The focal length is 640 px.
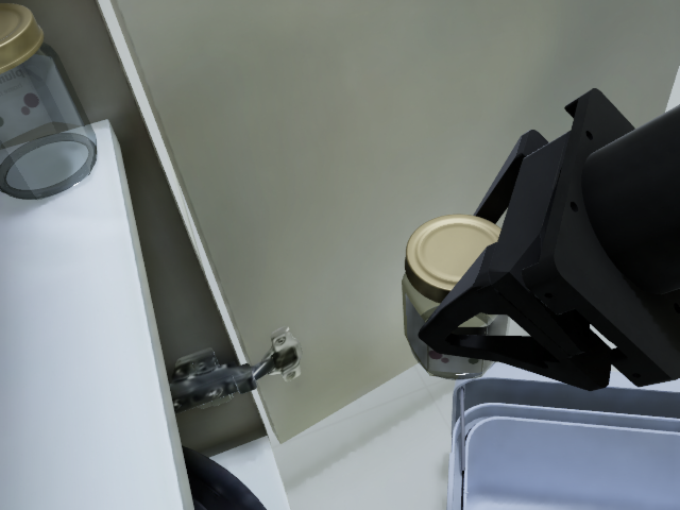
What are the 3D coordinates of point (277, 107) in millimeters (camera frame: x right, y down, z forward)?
(-35, -83, 361)

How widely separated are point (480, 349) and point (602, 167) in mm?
93

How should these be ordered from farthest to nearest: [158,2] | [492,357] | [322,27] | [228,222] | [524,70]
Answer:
1. [524,70]
2. [228,222]
3. [322,27]
4. [158,2]
5. [492,357]

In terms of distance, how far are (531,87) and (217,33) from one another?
0.252m

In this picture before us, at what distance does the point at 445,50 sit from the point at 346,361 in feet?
0.916

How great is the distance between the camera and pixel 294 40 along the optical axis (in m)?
0.341

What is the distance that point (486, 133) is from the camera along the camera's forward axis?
471mm

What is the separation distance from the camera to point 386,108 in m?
0.405

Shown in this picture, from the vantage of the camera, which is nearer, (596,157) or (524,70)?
(596,157)

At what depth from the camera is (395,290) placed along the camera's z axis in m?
0.533

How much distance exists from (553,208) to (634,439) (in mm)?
394

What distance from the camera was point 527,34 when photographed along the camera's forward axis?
43.1 centimetres

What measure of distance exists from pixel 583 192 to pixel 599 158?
14 mm

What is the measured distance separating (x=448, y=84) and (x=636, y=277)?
0.241 m

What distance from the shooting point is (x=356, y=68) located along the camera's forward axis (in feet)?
1.226

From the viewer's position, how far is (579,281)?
7.80 inches

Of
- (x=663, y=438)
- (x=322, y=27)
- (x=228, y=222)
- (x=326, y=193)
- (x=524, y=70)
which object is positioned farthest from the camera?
(x=663, y=438)

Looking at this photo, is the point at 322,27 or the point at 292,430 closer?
the point at 322,27

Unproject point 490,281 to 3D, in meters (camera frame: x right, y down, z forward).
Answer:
(0.051, 0.009, 0.217)

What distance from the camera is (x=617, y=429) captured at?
0.520 metres

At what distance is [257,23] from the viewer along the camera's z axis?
1.064 ft

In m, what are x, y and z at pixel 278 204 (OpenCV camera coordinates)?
(-0.039, -0.032, 0.406)

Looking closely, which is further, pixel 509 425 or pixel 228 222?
pixel 509 425
